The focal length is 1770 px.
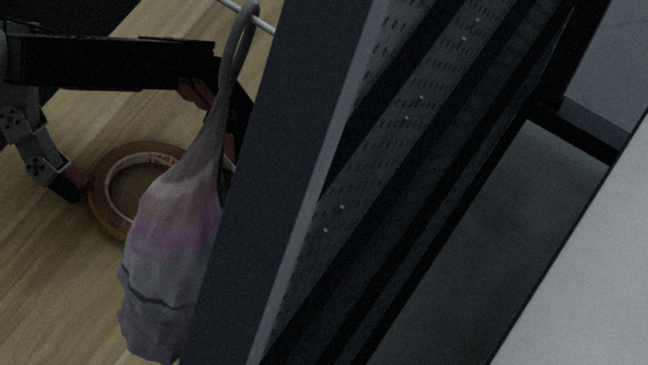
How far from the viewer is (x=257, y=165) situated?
33.26 inches

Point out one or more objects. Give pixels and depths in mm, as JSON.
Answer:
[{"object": "tan brown tape", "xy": [169, 159], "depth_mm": 1536}]

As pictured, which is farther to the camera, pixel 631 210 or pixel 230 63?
pixel 631 210

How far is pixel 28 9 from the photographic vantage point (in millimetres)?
1902

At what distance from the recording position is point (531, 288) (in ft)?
7.712

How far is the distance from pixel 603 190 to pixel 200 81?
34.6cm

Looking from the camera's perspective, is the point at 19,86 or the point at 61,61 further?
the point at 19,86

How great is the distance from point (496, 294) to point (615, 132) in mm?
286

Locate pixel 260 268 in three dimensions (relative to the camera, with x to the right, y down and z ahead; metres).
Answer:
(-0.032, 0.044, 0.899)

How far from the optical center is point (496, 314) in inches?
91.05

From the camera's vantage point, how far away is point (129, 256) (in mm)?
1044

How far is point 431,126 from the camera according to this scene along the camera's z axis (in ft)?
4.951

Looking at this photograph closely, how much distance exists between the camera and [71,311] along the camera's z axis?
4.728 feet

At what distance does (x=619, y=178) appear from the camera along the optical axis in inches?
58.39

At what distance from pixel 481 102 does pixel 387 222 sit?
0.266m

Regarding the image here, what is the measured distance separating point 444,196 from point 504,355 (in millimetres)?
520

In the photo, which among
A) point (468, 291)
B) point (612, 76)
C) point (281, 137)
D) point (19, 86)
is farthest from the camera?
point (612, 76)

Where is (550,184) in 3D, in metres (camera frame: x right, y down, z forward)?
(0.316, 0.002, 2.466)
